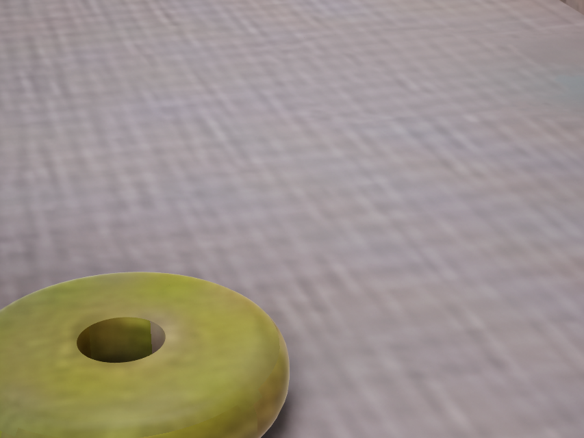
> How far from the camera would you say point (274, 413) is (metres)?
0.253 m
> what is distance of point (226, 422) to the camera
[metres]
0.241 m
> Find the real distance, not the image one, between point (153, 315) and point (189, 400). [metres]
0.034 m
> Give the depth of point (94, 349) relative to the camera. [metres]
0.270 m
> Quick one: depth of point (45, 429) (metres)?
0.236 m
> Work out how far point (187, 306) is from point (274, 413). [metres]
0.034 m
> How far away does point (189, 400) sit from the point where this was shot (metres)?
0.242 m
